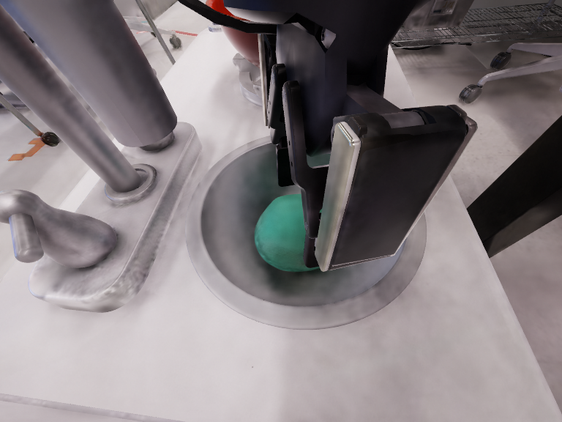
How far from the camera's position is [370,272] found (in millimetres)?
159

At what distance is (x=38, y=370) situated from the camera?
113 millimetres

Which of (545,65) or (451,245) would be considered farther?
(545,65)

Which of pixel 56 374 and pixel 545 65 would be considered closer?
pixel 56 374

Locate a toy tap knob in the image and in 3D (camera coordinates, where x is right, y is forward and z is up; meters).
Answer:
(72, 250), at (-0.105, 0.111, -0.019)

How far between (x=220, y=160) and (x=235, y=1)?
132 millimetres

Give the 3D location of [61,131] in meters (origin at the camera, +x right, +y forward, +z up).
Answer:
(-0.110, 0.111, 0.040)

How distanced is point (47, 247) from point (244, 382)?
4.47 inches

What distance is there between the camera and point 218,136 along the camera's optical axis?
0.215m

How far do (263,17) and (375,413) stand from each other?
0.152 meters

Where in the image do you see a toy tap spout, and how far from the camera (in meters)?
(135, 93), 0.057 meters

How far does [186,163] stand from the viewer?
18.1 cm

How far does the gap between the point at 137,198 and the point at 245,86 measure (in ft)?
0.551

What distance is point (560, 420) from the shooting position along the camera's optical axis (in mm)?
92

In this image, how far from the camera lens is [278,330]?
0.382ft

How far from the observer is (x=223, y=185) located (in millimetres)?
194

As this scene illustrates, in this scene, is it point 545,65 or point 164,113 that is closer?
point 164,113

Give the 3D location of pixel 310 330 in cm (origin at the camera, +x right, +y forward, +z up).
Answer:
(1.5, 11.5, -6.1)

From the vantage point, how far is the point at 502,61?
1.054 meters
